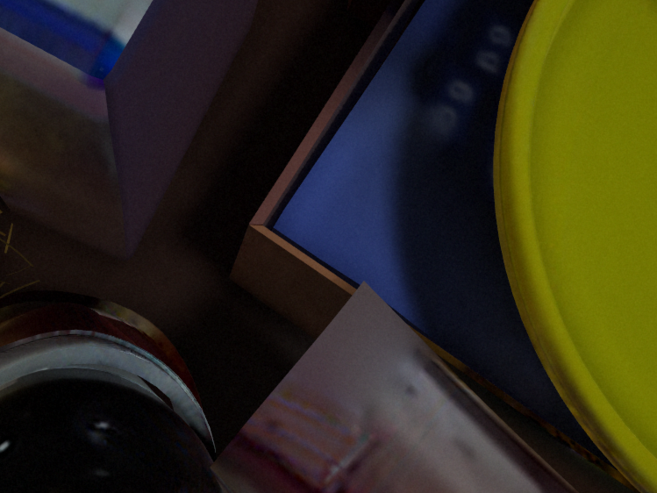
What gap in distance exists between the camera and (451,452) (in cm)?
17.9

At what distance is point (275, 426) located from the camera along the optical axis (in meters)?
0.166

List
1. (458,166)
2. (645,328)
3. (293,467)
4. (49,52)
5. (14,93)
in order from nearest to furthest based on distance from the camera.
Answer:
(49,52), (14,93), (293,467), (645,328), (458,166)

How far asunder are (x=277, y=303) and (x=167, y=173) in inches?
2.13

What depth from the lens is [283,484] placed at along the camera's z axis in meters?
0.164

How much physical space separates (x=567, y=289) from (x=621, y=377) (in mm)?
22

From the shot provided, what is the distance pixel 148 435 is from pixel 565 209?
0.099 meters

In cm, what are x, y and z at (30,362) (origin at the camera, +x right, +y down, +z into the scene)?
(-6.3, 2.5, 18.8)

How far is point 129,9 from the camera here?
4.60 inches

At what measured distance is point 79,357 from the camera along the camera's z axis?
19.1 cm

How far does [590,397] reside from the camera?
167 millimetres

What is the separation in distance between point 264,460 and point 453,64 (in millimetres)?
123

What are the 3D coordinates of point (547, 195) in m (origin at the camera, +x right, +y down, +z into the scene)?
(0.048, -0.011, 0.190)

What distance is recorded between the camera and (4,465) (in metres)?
0.156

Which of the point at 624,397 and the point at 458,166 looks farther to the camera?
the point at 458,166

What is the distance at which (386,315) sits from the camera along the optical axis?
0.589 ft

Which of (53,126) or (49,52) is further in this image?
(53,126)

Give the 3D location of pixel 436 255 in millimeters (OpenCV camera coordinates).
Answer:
(28, 2, 227)

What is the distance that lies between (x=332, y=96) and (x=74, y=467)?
0.104m

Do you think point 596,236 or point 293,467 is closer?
point 293,467

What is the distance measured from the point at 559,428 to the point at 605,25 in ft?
0.330

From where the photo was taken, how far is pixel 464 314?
8.83 inches

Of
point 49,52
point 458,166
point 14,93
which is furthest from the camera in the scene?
point 458,166
